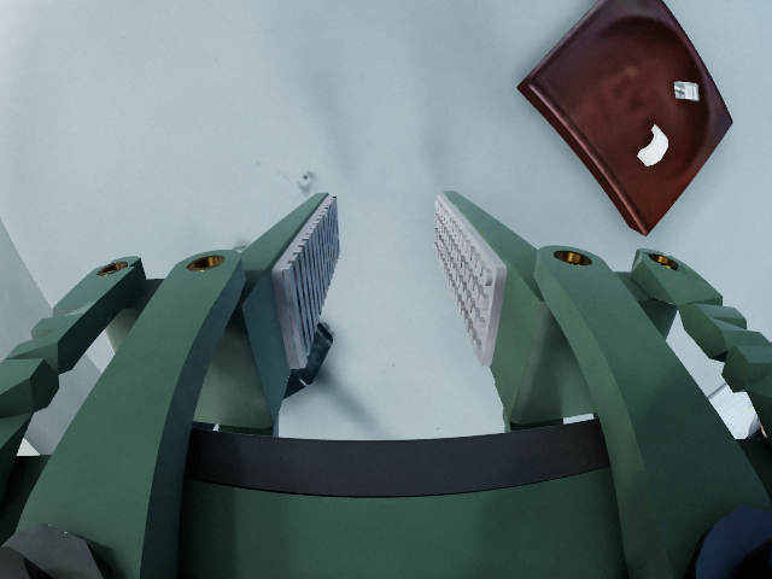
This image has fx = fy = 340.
How far are the gripper fingertips from the point at 601,129 in centimetres? Roughly is fine.
=> 11
Work out how far the gripper fingertips are from the brown wooden block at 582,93. [centimetres] Roughly is fine.
=> 11
Work out how much the end effector should move sideways and vertically to point at the point at 578,37. [centimetres] Roughly is fine.
=> 8 to the right, 8 up
How much should the claw move across and up or down to aim at the point at 623,202 in centimetres? Roughly is fine.
=> 12 to the right, 1 up
